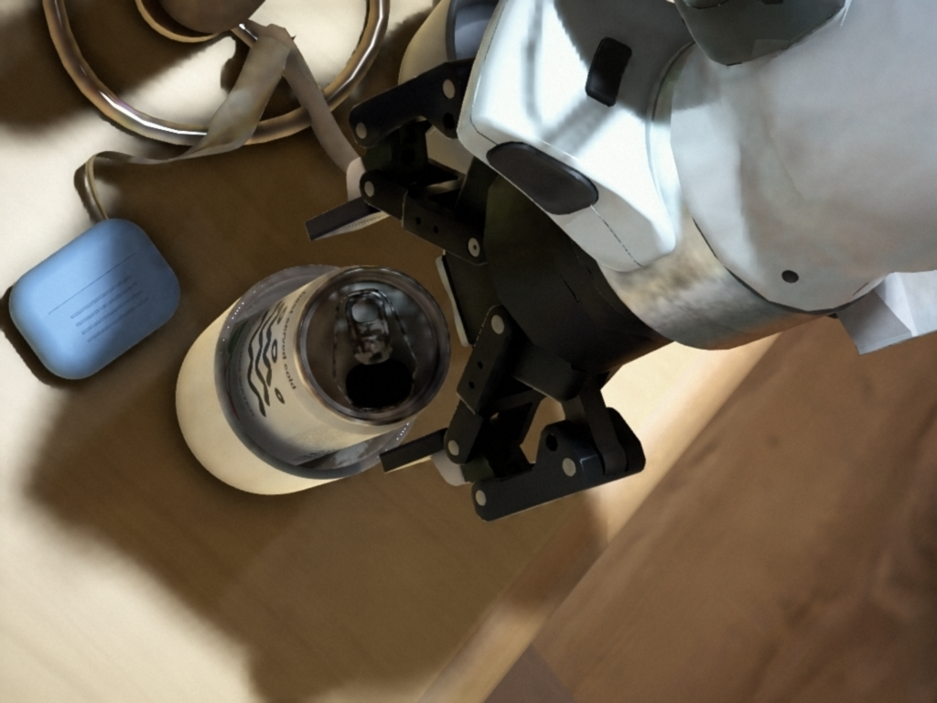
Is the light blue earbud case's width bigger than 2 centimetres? Yep
